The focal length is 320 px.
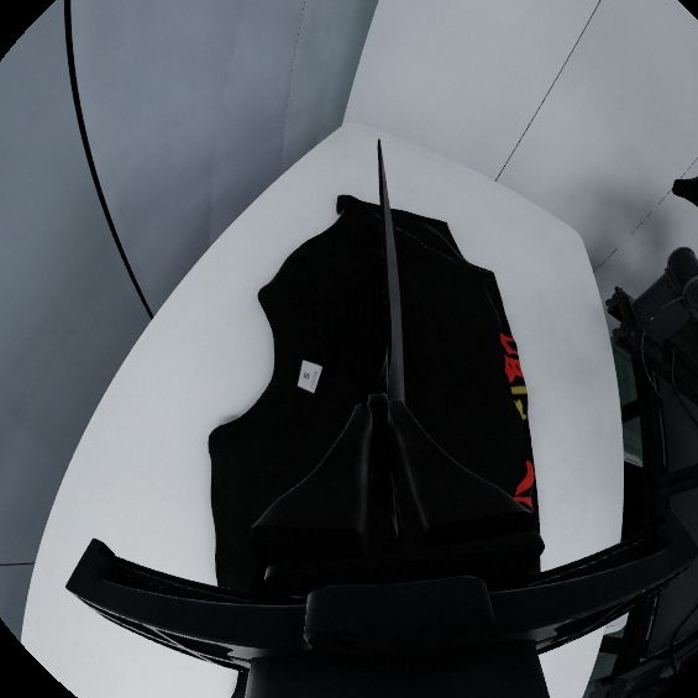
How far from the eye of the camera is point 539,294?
1.352 feet

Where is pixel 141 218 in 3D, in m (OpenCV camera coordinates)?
(-0.222, -0.135, 0.266)

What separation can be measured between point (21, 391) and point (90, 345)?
0.099 m

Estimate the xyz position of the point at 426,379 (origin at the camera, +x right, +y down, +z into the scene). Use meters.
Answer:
(0.070, 0.028, 0.281)

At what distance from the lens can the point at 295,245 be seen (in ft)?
1.154

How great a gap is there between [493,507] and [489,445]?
0.248 m

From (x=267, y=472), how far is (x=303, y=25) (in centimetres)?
60.6

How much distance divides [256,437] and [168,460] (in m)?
0.082

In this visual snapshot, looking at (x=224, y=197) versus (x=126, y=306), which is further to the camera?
(x=224, y=197)

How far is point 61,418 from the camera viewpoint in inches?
9.28

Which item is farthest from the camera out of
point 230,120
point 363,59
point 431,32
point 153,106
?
point 363,59

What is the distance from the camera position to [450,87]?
47.6 centimetres

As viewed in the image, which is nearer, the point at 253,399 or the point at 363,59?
the point at 253,399

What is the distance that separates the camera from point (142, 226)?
0.275 m

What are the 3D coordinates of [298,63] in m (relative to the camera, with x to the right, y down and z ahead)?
(-0.094, -0.478, 0.376)

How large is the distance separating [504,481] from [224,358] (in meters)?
0.281

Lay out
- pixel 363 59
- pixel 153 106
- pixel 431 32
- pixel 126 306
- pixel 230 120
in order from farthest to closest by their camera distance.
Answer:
pixel 363 59
pixel 431 32
pixel 230 120
pixel 126 306
pixel 153 106

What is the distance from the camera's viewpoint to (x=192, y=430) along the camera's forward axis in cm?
23.4

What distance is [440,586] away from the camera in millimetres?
27

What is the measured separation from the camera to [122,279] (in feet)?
0.920

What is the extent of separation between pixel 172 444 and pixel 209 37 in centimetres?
40.1

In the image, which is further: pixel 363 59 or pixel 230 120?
pixel 363 59

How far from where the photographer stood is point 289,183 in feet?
1.344
